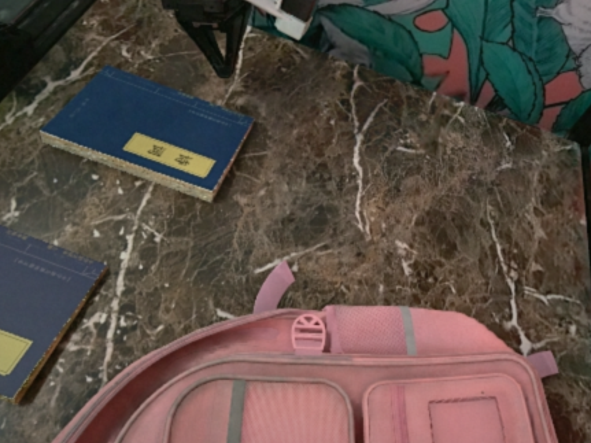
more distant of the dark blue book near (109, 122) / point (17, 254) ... the dark blue book near (109, 122)
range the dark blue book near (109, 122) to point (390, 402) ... 41 centimetres
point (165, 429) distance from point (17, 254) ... 22 centimetres
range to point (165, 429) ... 40 centimetres
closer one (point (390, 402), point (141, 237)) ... point (390, 402)
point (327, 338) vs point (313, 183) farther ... point (313, 183)
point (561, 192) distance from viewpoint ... 68 centimetres
